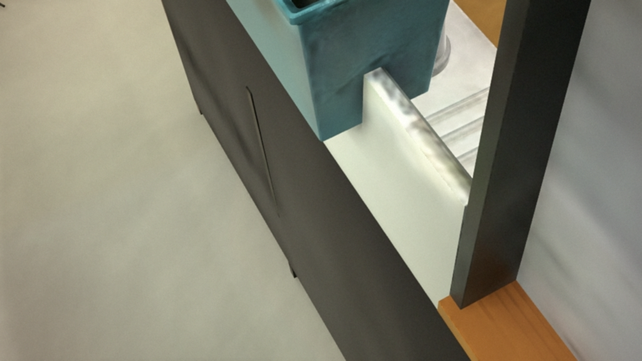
**Question:** depth check: the spot at (63,39) beyond the spot at (321,110)? Yes or no?
**Answer:** Yes.

**Question:** how far apart the spot at (584,358) and the spot at (73,284)
Answer in centimetres.
**Answer:** Around 86.8 cm.

**Question:** Determine whether the spot at (73,284) is positioned farther from the camera than the spot at (505,287). Yes or no?
**Answer:** Yes.

**Question:** From the camera, how far is the spot at (21,120) in centimetres?
**Answer:** Around 128.0 cm.

